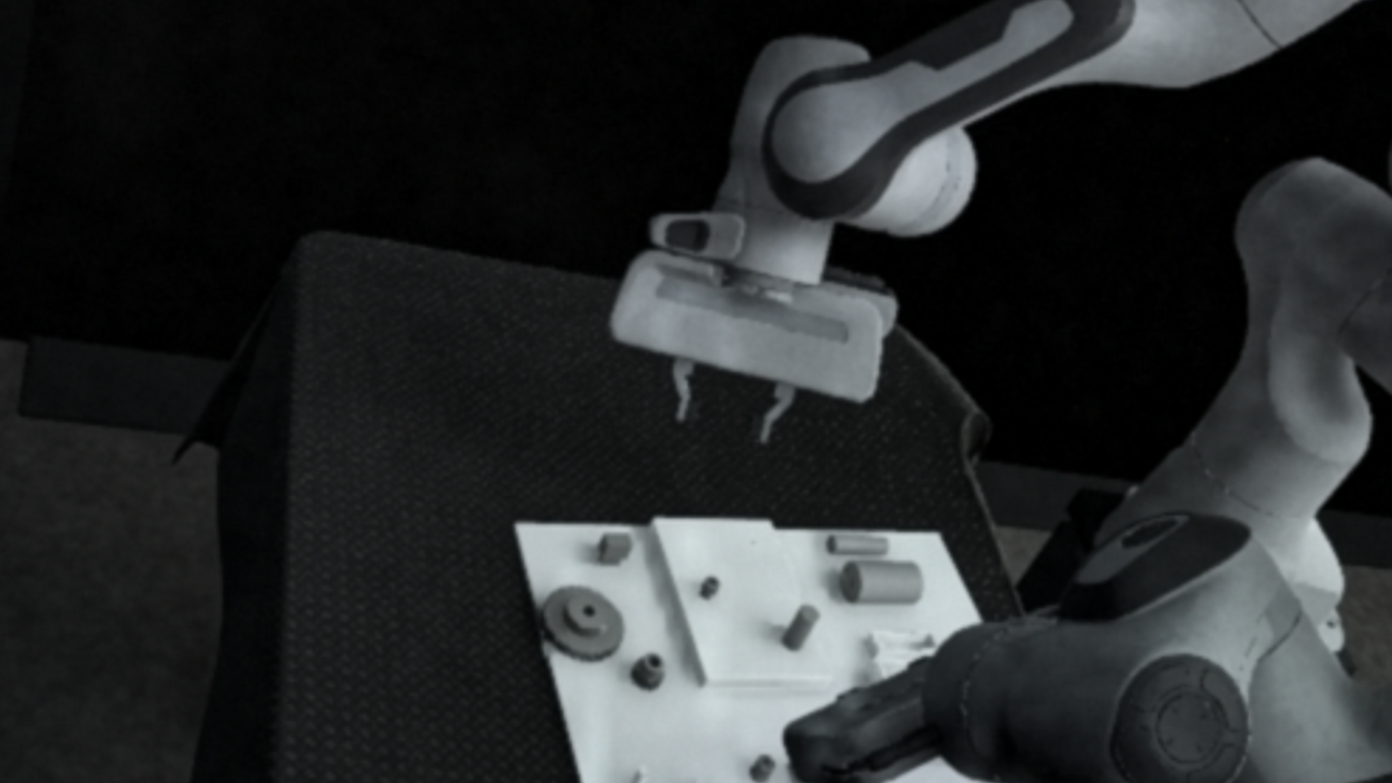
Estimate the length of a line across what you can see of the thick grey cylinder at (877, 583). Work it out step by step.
Physical size: about 6.6 cm
Edge pixels: (840, 583), (924, 583)
Size in the image = 924 - 840 = 84 px
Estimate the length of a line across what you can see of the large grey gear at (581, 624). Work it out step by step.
Physical size: about 6.2 cm
Edge pixels: (551, 594), (611, 654)
Size in the image = sqrt((611 - 551)^2 + (654 - 594)^2) = 85 px
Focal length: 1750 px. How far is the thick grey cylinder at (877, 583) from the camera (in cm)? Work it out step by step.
Distance from the camera = focal length * physical size / size in the image = 1750 * 6.6 / 84 = 137.5 cm
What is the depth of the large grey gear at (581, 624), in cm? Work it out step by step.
Distance from the camera = focal length * physical size / size in the image = 1750 * 6.2 / 85 = 127.6 cm
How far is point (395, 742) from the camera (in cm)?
116.9
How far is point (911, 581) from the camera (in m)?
1.385
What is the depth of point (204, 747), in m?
1.383
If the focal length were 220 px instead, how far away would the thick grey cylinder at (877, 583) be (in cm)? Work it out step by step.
Distance from the camera = focal length * physical size / size in the image = 220 * 6.6 / 84 = 17.3 cm
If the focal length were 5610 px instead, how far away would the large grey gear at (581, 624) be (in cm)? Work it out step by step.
Distance from the camera = focal length * physical size / size in the image = 5610 * 6.2 / 85 = 409.2 cm
